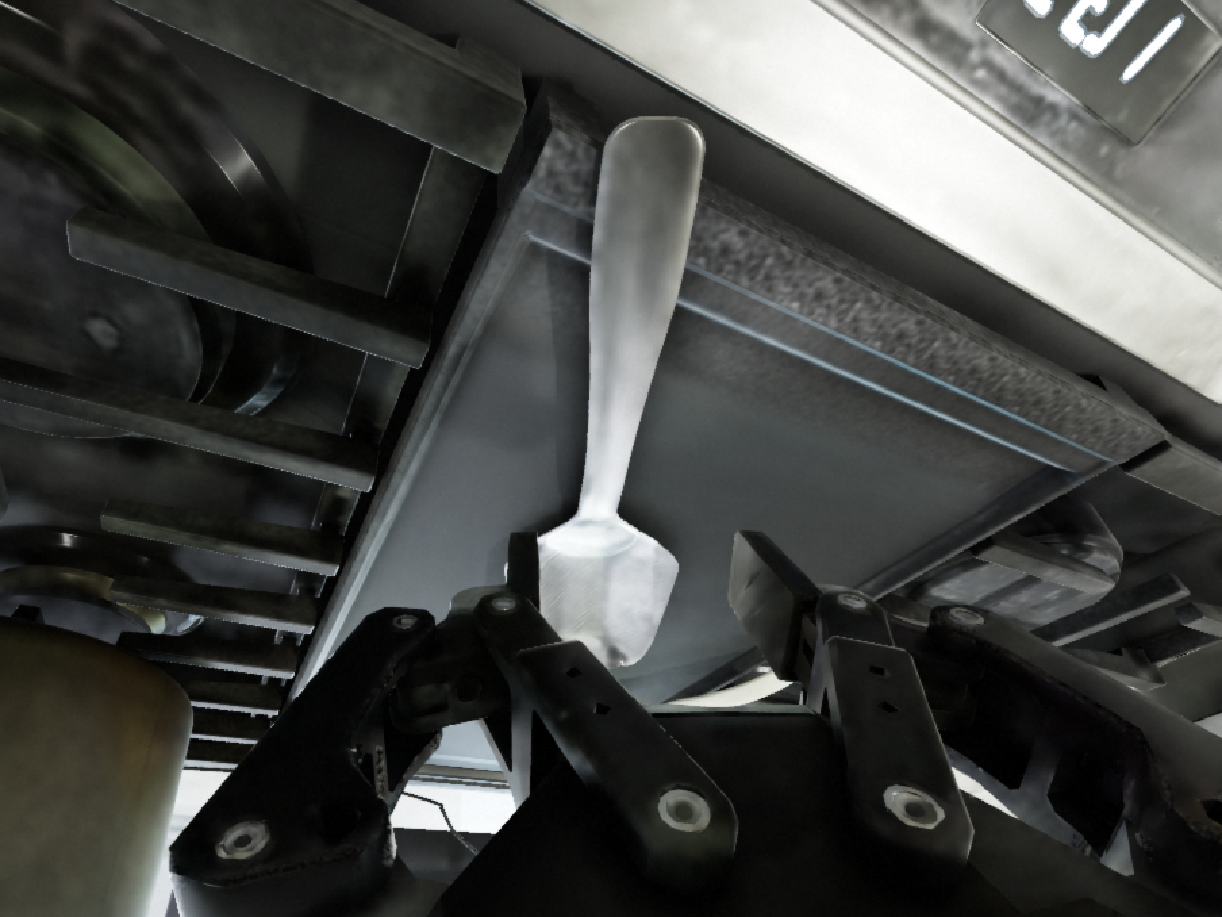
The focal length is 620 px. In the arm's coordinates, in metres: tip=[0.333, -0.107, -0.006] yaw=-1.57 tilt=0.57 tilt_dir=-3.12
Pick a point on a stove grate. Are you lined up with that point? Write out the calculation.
Stove grate: at (1202, 633)
Where the gripper would land: (615, 448)
Offset right in the picture ≈ 0.377 m
Offset up in the picture ≈ -0.185 m
Picture right, in the arm's axes = (cos(yaw), sin(yaw)) = (cos(-1.57), sin(-1.57)) = (0.001, -1.000)
Picture up, in the arm's axes = (-sin(yaw), cos(yaw)) = (1.000, 0.001)
Move = offset right * picture right + offset up * picture up = 0.377 * (0.001, -1.000) + (-0.185) * (1.000, 0.001) = (-0.185, -0.377) m
Goal = tip + move = (0.333, -0.107) + (-0.185, -0.377) = (0.148, -0.484) m
Distance to move = sqrt((-0.185)^2 + (-0.377)^2) = 0.420 m
Lined up (within 0.02 m)? 0.420 >= 0.02, so no
